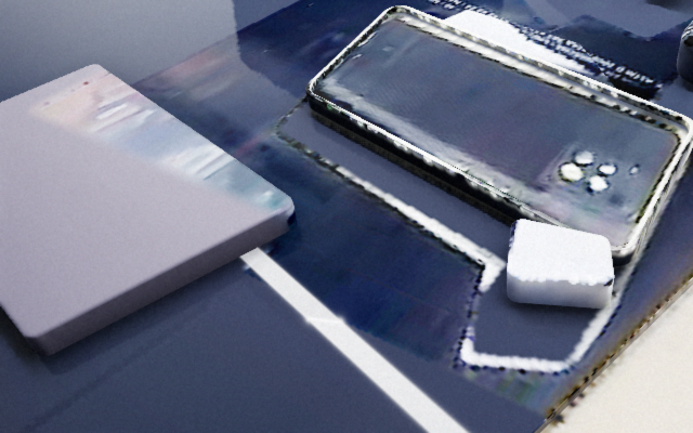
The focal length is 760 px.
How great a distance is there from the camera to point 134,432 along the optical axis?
9.72 inches

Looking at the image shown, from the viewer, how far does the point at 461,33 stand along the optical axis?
0.37 m

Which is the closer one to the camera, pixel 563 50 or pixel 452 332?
pixel 452 332

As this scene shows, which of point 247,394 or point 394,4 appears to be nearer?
point 247,394

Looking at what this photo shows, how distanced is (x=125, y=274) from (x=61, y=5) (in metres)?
0.27

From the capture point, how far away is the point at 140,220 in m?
0.30

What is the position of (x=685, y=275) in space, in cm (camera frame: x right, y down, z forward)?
(11.6, 2.0, 25.9)

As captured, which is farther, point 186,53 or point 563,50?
point 186,53

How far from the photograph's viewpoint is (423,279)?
27.5 centimetres

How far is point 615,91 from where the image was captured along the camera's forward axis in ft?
1.04

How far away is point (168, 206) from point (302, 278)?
6.6 cm

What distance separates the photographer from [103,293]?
276 mm

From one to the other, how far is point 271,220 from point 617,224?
0.421 feet

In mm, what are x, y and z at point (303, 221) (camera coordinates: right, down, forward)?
(-17, 2, 306)

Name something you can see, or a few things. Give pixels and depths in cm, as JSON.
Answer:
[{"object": "white block", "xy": [576, 263], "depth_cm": 25.1}, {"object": "phone case", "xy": [415, 110], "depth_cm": 33.3}]

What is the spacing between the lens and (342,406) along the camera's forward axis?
0.24m

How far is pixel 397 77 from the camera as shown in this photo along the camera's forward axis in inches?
13.90

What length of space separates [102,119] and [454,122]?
0.17 meters
